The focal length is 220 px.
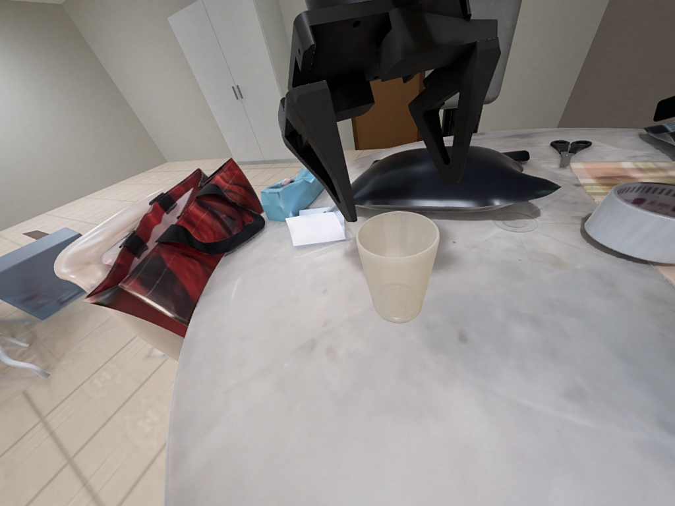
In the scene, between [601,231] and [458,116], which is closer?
[458,116]

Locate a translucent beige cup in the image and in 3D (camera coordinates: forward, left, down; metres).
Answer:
(390,261), at (0.162, -0.040, 0.007)

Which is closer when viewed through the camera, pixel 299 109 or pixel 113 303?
pixel 299 109

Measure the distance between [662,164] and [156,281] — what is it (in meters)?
0.795

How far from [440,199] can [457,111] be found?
193mm

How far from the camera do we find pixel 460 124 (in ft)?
0.480

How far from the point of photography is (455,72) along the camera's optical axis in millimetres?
138

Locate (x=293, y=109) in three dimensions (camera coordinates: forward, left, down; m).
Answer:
(0.106, 0.022, -0.070)

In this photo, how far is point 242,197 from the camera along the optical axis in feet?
1.665

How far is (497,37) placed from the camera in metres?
0.124

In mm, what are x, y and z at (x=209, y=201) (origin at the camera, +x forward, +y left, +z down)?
(444, 263, -105)

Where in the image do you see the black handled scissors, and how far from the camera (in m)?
(565, 160), 0.406 m

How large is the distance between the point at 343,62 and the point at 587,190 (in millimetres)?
433

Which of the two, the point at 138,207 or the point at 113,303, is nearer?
the point at 113,303

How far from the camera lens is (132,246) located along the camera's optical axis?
356 millimetres

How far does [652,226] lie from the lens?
20.8 centimetres

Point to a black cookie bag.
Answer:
[667, 133]

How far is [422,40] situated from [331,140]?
70 millimetres

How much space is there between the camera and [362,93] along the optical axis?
0.510 feet

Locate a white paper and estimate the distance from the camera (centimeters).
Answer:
(325, 230), 34.9 centimeters

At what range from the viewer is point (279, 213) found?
429mm
